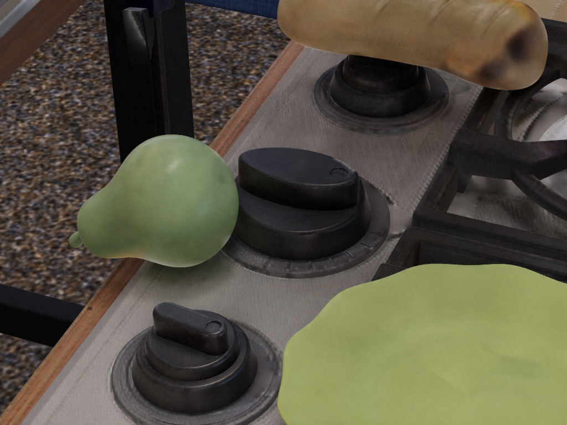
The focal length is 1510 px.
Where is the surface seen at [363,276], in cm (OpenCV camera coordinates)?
(2.5, 2.0, 47.2)

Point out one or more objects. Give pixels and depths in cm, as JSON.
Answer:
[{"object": "stove knob", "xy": [289, 208], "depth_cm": 48.0}, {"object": "green pear", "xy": [159, 185], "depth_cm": 44.9}]

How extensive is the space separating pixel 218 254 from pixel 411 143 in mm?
89

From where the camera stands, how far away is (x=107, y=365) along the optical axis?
44.2 cm

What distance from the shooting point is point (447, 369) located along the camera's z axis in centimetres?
40.5

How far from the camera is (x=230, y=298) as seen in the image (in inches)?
18.28

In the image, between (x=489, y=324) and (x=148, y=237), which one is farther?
(x=148, y=237)

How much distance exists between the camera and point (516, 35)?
51.2 centimetres

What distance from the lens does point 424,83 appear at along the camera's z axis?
21.34 inches

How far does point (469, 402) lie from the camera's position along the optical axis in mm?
395

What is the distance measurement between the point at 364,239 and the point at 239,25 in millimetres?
1189

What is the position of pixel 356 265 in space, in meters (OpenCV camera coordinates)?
(0.023, 0.017, 0.476)

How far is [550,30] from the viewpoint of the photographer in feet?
1.87

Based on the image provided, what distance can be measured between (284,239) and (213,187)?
3.2 cm

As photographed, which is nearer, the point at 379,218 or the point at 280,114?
the point at 379,218

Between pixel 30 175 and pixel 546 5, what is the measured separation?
742 millimetres

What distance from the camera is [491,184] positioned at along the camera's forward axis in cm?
50.9

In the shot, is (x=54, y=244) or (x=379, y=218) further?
(x=54, y=244)
